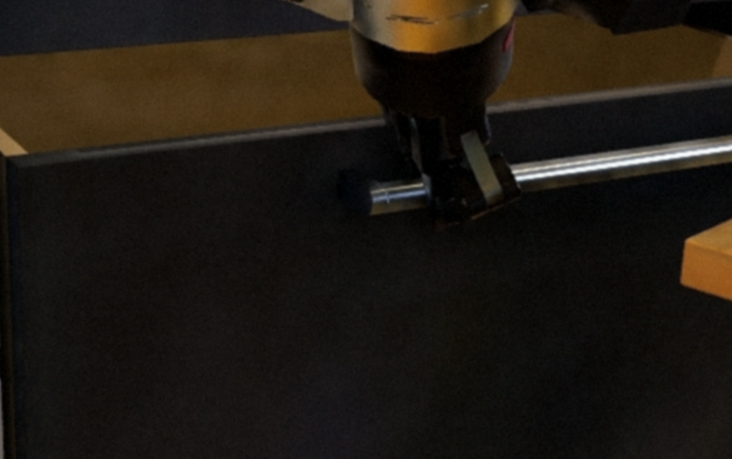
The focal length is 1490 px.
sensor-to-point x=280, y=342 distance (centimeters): 81
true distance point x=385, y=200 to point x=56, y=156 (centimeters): 17
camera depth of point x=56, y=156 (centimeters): 72
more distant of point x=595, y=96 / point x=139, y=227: point x=595, y=96
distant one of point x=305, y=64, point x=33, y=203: point x=305, y=64
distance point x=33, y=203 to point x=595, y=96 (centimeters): 34
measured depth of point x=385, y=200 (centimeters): 77
